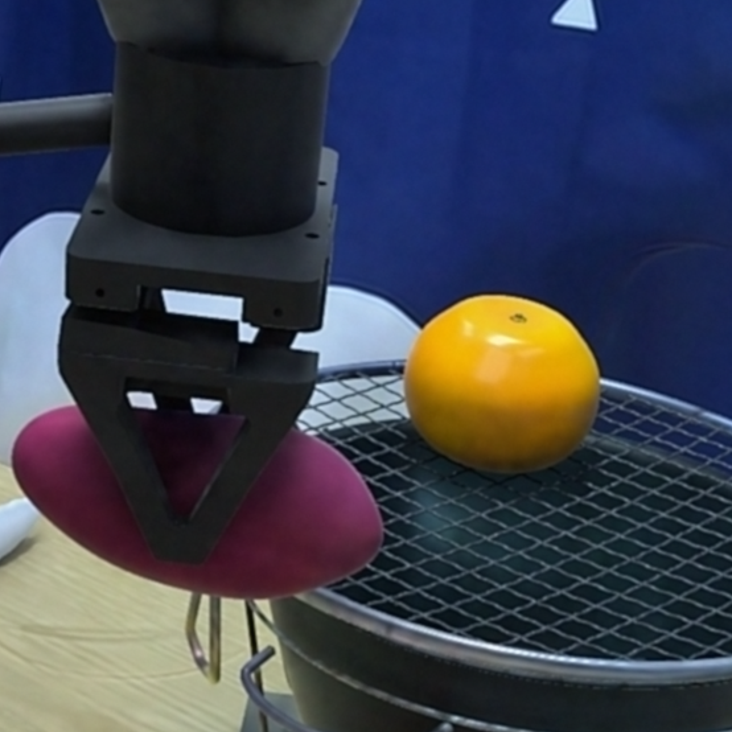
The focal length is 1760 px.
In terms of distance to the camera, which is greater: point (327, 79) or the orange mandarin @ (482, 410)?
orange mandarin @ (482, 410)
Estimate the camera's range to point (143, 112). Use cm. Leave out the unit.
45.0
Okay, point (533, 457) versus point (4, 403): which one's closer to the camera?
point (533, 457)
